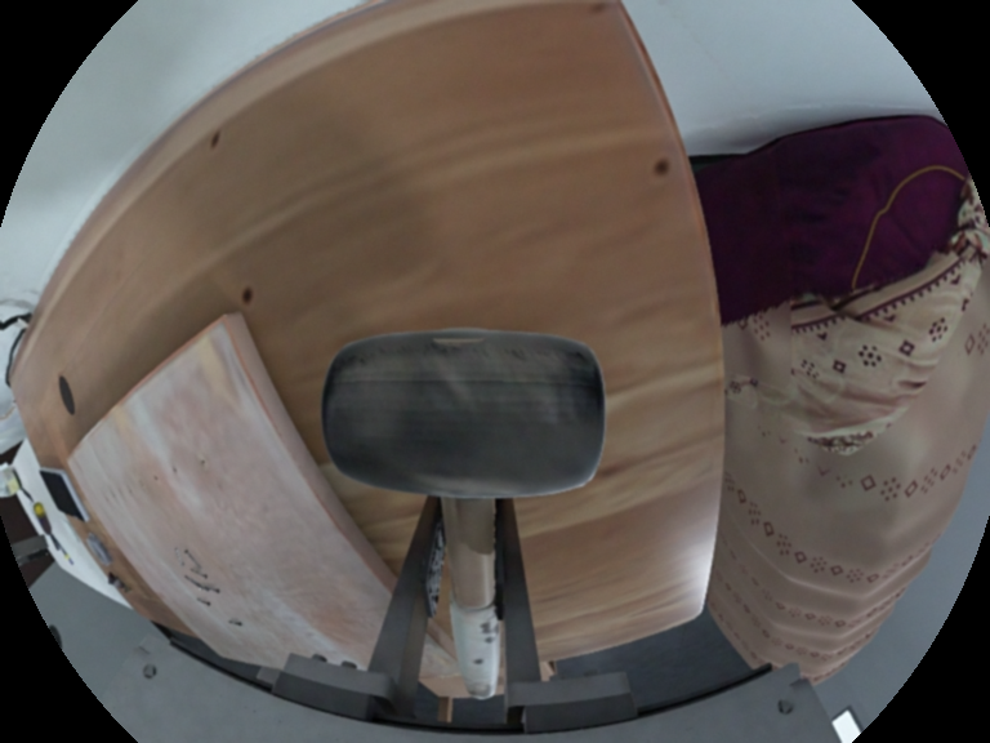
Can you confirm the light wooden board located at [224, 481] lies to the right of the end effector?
No
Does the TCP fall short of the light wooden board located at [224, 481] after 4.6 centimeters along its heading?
No
